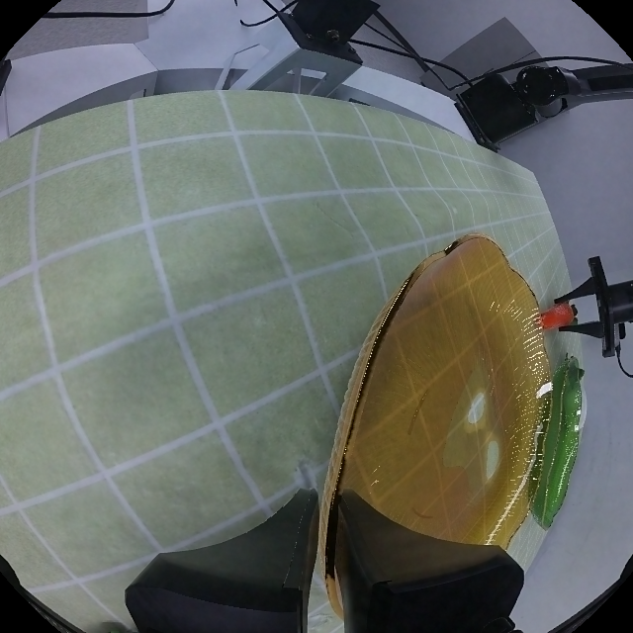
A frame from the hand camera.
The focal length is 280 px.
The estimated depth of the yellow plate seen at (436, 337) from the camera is 150mm.
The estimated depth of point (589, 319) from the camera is 1128mm.
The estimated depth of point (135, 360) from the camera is 78mm.
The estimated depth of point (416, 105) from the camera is 307mm.
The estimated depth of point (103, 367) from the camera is 72mm.
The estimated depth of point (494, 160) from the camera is 307mm.
